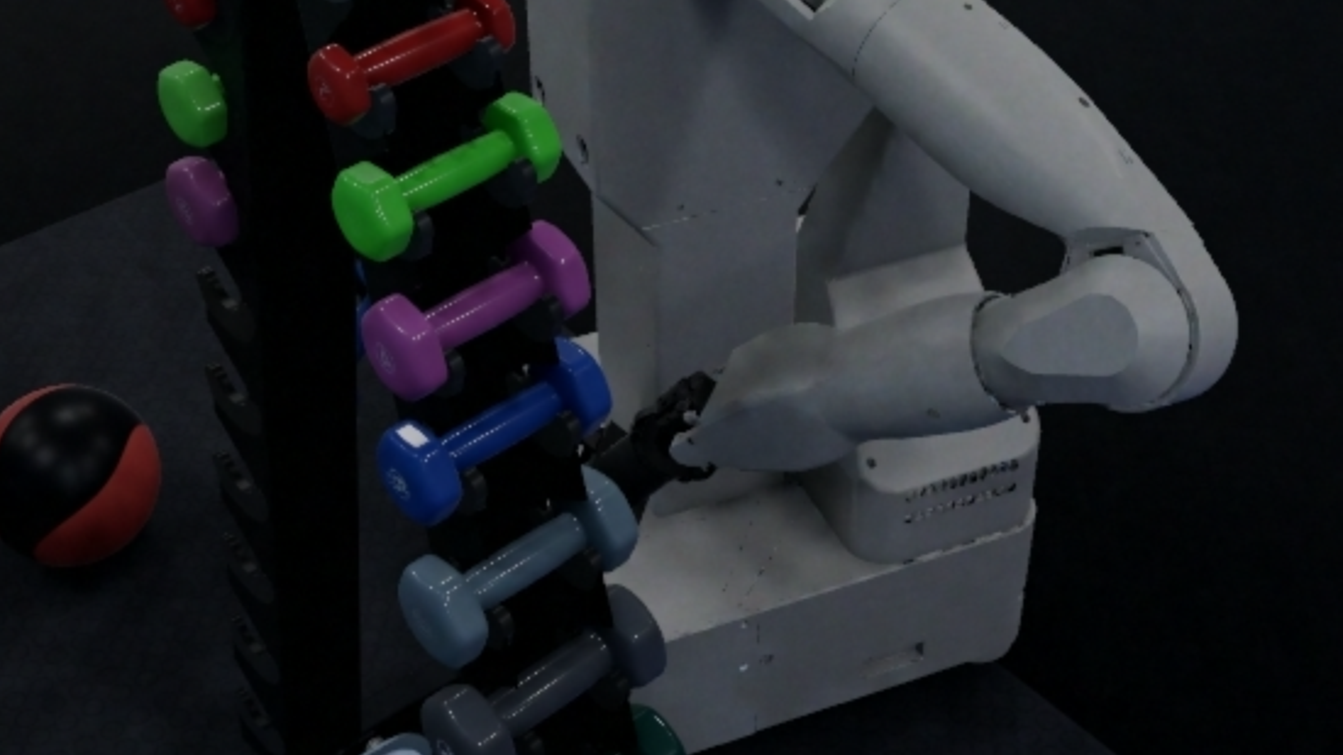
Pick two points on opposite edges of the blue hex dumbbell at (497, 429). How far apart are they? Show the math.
Actual size ≈ 17.9 cm
Edges: (388, 489), (602, 372)
Apparent size = √((602 − 388)² + (489 − 372)²) = 244 px
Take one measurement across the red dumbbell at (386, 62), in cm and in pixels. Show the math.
Actual size ≈ 14.5 cm
Edges: (312, 97), (507, 6)
Apparent size = √((507 − 312)² + (97 − 6)²) = 215 px
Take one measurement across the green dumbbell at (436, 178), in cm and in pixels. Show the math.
Actual size ≈ 16.3 cm
Edges: (339, 227), (551, 121)
Apparent size = √((551 − 339)² + (227 − 121)²) = 237 px
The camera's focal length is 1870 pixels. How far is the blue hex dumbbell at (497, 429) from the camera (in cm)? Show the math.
Distance from the camera = focal length × actual size / apparent size = 1870 × 17.9 / 244 = 137.2 cm
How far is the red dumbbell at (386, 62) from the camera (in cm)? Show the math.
Distance from the camera = focal length × actual size / apparent size = 1870 × 14.5 / 215 = 126.1 cm
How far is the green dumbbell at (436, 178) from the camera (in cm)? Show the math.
Distance from the camera = focal length × actual size / apparent size = 1870 × 16.3 / 237 = 128.6 cm
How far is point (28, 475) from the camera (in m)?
2.231
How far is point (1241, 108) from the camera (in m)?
3.121
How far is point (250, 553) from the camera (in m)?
2.373
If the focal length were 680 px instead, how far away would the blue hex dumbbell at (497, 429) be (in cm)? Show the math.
Distance from the camera = focal length × actual size / apparent size = 680 × 17.9 / 244 = 49.9 cm
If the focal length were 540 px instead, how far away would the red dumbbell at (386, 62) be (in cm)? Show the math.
Distance from the camera = focal length × actual size / apparent size = 540 × 14.5 / 215 = 36.4 cm
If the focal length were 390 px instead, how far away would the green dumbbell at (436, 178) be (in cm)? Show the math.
Distance from the camera = focal length × actual size / apparent size = 390 × 16.3 / 237 = 26.8 cm
